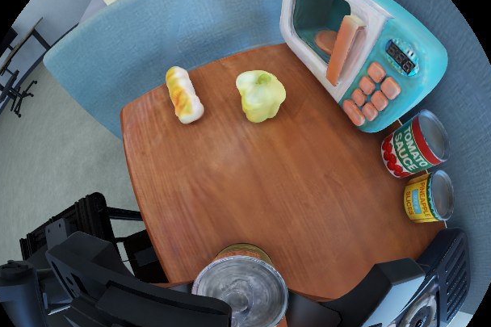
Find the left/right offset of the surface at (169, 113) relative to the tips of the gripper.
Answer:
left by 107 millimeters
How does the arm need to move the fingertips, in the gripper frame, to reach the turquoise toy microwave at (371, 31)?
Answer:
right by 123 millimeters; up by 231 millimeters; forward by 47 millimeters
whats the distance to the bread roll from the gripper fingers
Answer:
approx. 236 millimeters
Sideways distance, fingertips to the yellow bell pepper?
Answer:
right by 16 millimeters
